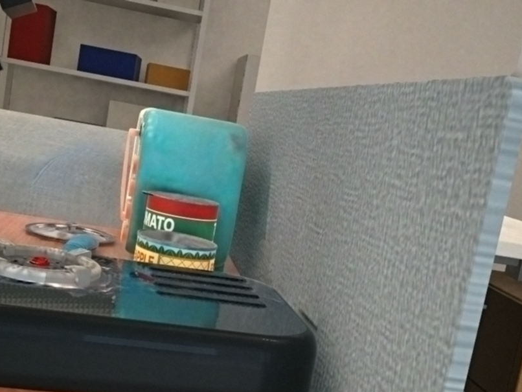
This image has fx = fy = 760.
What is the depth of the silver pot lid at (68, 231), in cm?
89.7
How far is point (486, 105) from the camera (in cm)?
32.0
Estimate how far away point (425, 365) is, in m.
0.341
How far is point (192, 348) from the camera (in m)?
0.420
